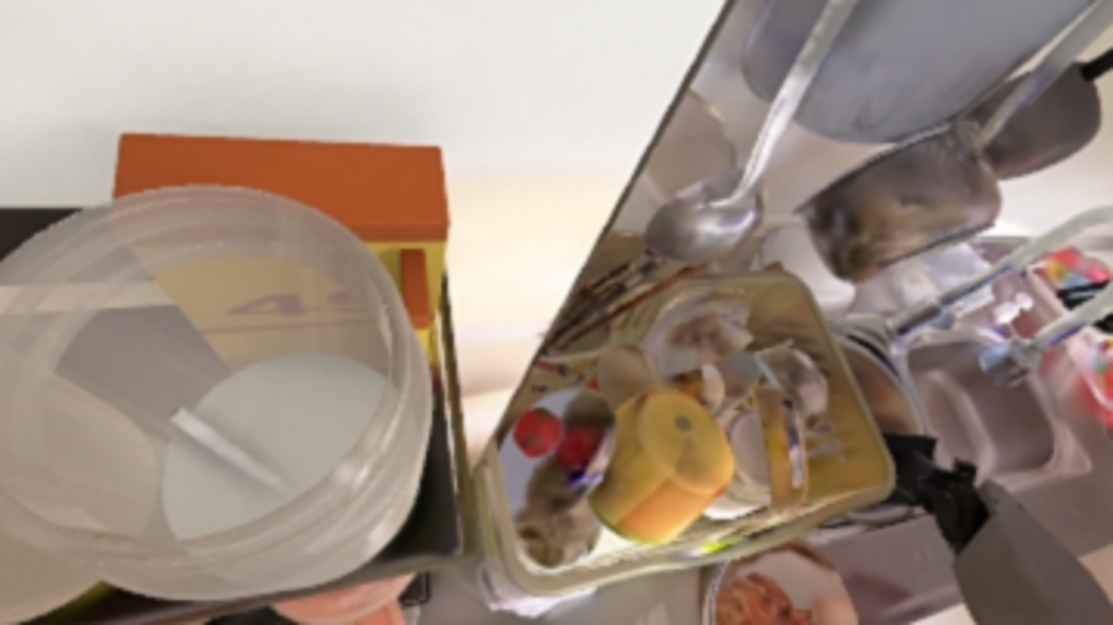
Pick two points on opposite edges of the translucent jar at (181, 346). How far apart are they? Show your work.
Actual span ≈ 6.6 cm
Edges: (181, 186), (181, 600)
Apparent span = 600 - 186 = 414 px
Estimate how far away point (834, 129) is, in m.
0.417
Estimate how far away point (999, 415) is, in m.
1.173
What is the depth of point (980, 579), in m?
0.603
